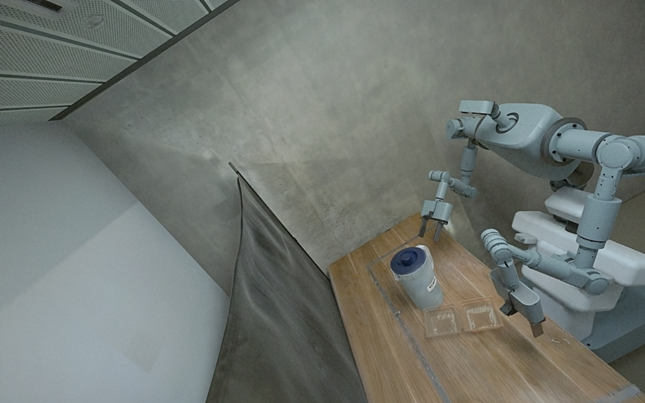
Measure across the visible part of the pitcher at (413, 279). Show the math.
Physical span ≈ 14.8 cm
Opposite edges: (401, 284), (434, 273)
Apparent span = √((434 − 401)² + (284 − 273)²) = 35 px
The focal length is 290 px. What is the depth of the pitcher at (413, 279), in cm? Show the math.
Distance from the camera = focal length × physical span ÷ apparent span = 290 × 14.8 ÷ 35 = 122.6 cm
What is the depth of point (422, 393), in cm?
103.9
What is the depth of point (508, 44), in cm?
166.1
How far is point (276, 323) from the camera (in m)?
0.784
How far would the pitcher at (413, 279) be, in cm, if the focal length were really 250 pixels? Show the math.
Distance from the camera = focal length × physical span ÷ apparent span = 250 × 14.8 ÷ 35 = 105.7 cm
